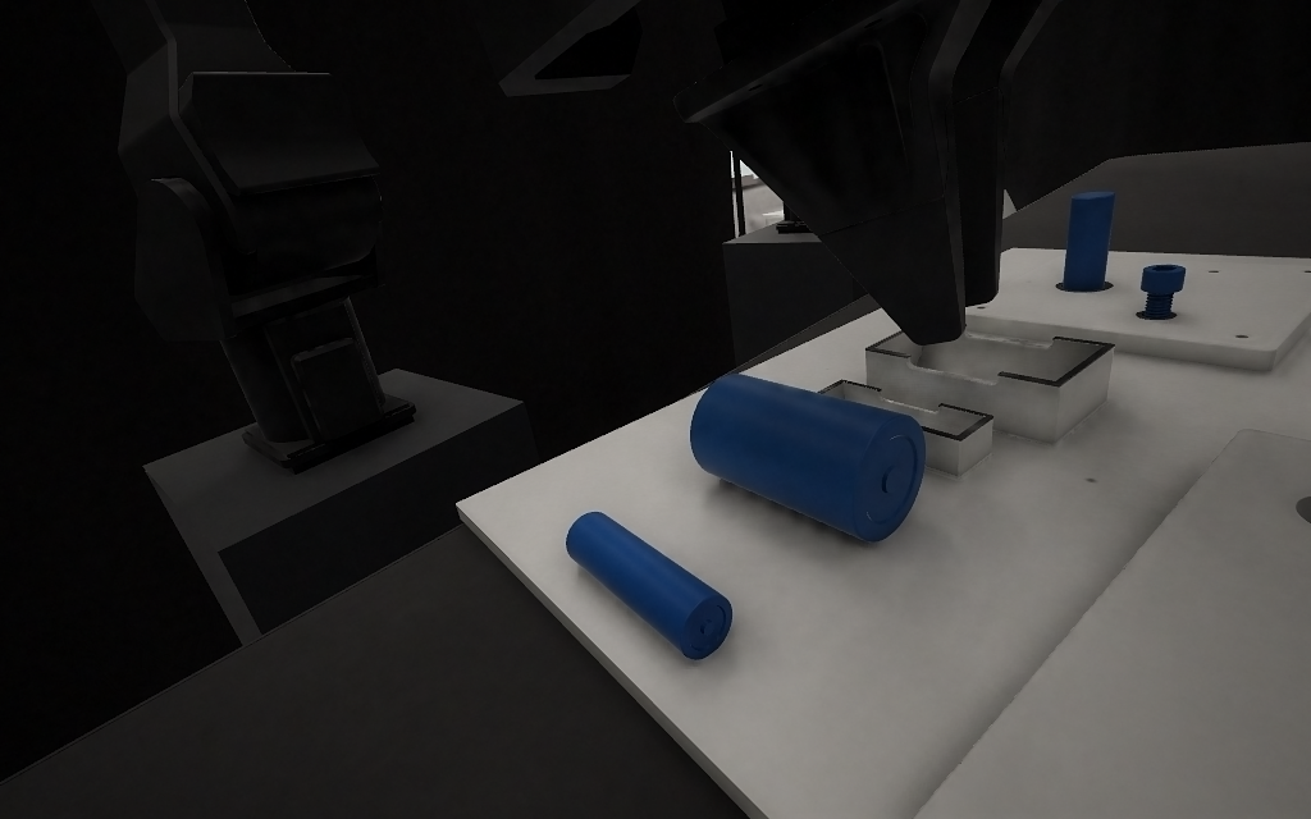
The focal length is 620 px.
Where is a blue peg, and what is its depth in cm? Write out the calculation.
Pixel: (1085, 222)
Edges: (1083, 290), (1093, 192)
Size in pixels = sqrt((1093 - 1083)^2 + (290 - 192)^2) = 99 px
True size: about 4.2 cm
Distance from the camera = focal length * true size / size in pixels = 620 * 4.2 / 99 = 26.3 cm
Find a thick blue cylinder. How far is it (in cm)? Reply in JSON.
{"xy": [821, 466], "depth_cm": 15.2}
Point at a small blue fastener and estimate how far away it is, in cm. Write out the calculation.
Pixel: (1161, 277)
Edges: (1163, 265), (1163, 318)
Size in pixels = 318 - 265 = 53 px
True size: about 2.0 cm
Distance from the camera = focal length * true size / size in pixels = 620 * 2.0 / 53 = 23.4 cm
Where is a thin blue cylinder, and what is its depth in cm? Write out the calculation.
Pixel: (616, 548)
Edges: (628, 606), (669, 558)
Size in pixels = sqrt((669 - 628)^2 + (606 - 558)^2) = 63 px
True size: about 1.5 cm
Distance from the camera = focal length * true size / size in pixels = 620 * 1.5 / 63 = 14.8 cm
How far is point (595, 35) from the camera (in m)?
0.110
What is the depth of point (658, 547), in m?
0.173
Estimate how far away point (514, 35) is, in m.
0.089
